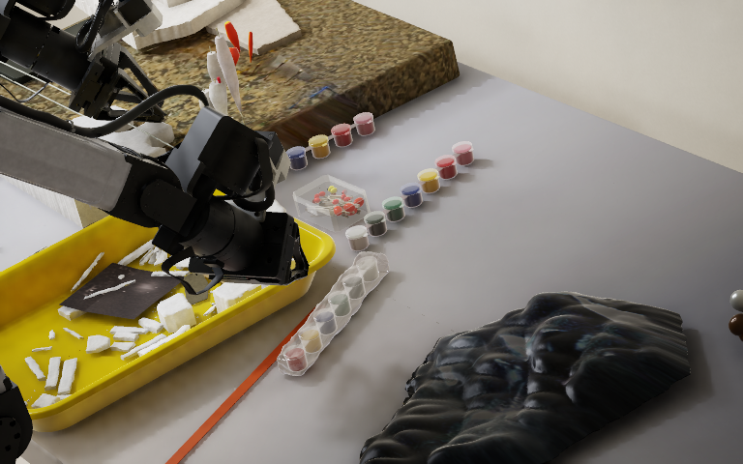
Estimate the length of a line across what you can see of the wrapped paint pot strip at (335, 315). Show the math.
Real size: about 3.6 cm
Opposite edges: (319, 302), (346, 324)
Size in the image = sqrt((346 - 319)^2 + (324 - 302)^2) = 35 px
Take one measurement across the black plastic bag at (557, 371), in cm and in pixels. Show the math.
Real size: about 34.0 cm
Opposite edges: (359, 460), (680, 316)
Size in the image = sqrt((680 - 359)^2 + (460 - 316)^2) = 352 px
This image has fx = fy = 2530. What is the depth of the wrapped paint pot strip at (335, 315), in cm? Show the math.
Distance from the camera = focal length * real size / size in the image = 2530 * 3.6 / 35 = 260.2 cm
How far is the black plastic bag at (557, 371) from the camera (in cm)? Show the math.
Distance from the camera = focal length * real size / size in the image = 2530 * 34.0 / 352 = 244.4 cm
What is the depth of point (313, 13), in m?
3.131
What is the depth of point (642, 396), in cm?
229.3
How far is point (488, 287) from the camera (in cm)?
255.8
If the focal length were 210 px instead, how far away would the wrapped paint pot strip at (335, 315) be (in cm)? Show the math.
Distance from the camera = focal length * real size / size in the image = 210 * 3.6 / 35 = 21.6 cm
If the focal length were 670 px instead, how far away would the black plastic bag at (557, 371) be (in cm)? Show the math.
Distance from the camera = focal length * real size / size in the image = 670 * 34.0 / 352 = 64.7 cm
